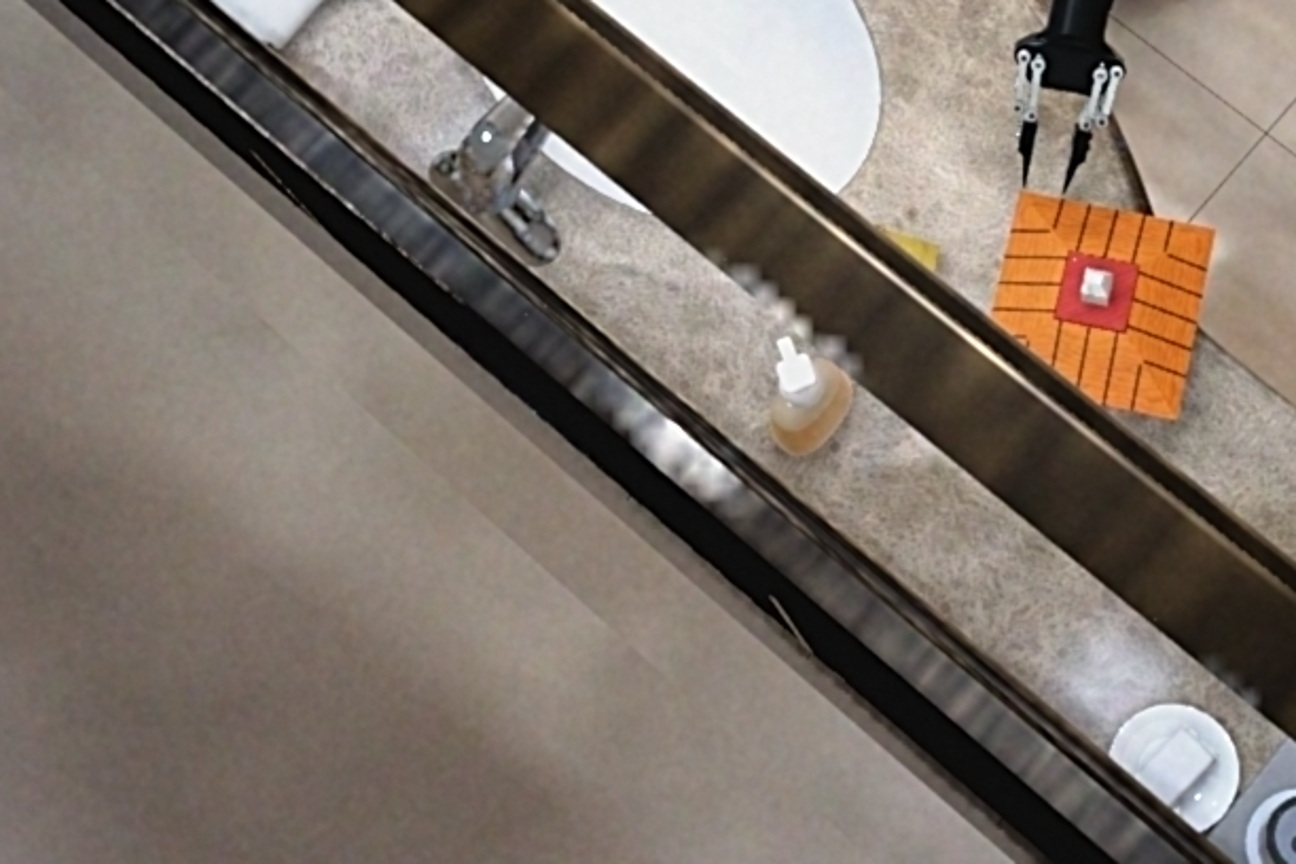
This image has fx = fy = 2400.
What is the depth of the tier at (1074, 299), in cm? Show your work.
True span ≈ 17.2 cm
Edges: (997, 283), (1196, 325)
Span in pixels = √((1196 − 997)² + (325 − 283)²) = 203 px
Distance from the camera = focal length × true span / span in pixels = 2400 × 17.2 / 203 = 203.3 cm
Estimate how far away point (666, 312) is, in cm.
221.2
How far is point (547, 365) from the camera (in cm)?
205.5
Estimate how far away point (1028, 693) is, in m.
1.892
